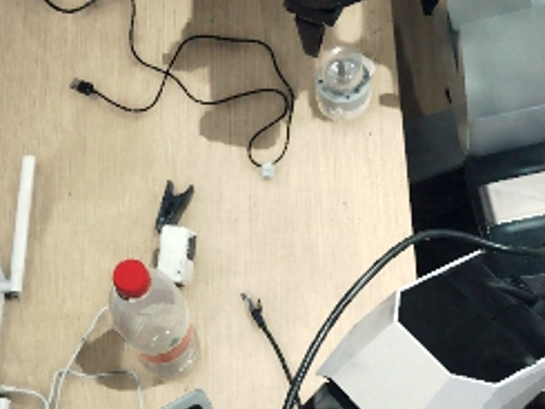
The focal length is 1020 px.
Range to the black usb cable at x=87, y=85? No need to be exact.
46 inches
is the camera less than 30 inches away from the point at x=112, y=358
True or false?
false
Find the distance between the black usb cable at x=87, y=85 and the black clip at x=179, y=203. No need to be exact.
8 inches
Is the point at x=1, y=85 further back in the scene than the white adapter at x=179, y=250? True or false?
true
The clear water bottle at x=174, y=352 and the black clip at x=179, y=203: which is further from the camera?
the black clip
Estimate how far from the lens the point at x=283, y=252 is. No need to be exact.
42 inches
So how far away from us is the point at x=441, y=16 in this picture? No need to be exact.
44 inches
